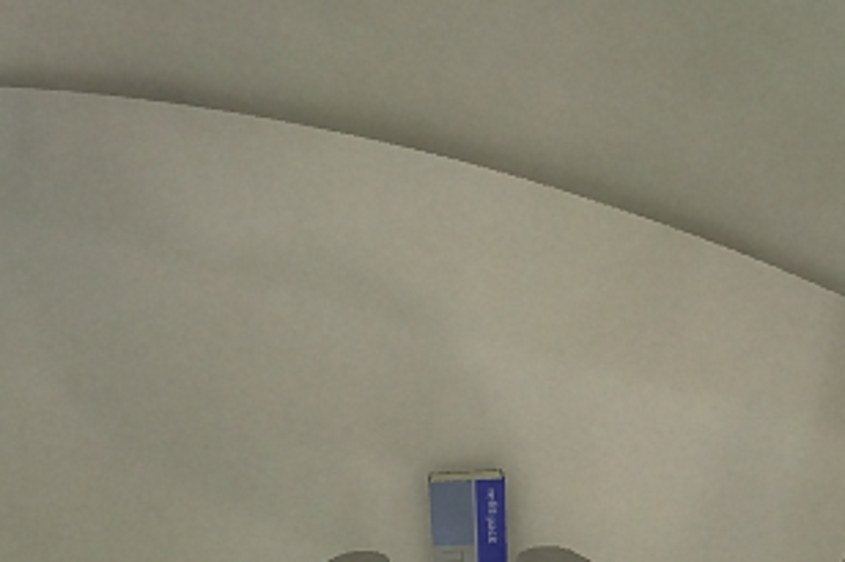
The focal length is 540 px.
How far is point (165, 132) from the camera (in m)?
0.220
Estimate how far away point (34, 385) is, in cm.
21.9
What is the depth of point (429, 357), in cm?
23.0
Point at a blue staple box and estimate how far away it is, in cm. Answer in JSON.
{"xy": [478, 538], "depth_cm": 21.8}
